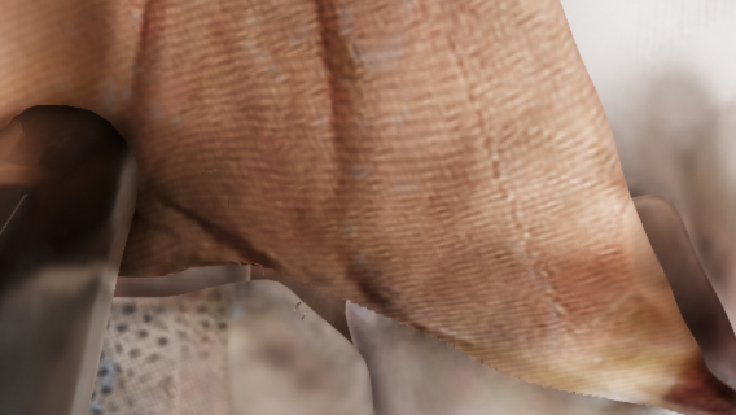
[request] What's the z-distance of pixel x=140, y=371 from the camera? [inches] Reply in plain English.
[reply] The estimated depth of pixel x=140, y=371 from the camera is 4.7 inches.
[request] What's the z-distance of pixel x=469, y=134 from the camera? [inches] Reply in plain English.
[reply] The estimated depth of pixel x=469, y=134 from the camera is 3.4 inches.
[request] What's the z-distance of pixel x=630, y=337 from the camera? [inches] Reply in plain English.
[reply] The estimated depth of pixel x=630, y=337 from the camera is 4.1 inches.
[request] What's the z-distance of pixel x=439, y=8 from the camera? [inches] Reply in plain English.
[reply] The estimated depth of pixel x=439, y=8 from the camera is 3.3 inches.
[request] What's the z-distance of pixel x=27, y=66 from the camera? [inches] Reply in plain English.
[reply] The estimated depth of pixel x=27, y=66 from the camera is 3.8 inches.
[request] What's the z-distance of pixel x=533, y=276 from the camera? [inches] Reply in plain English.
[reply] The estimated depth of pixel x=533, y=276 from the camera is 3.8 inches.
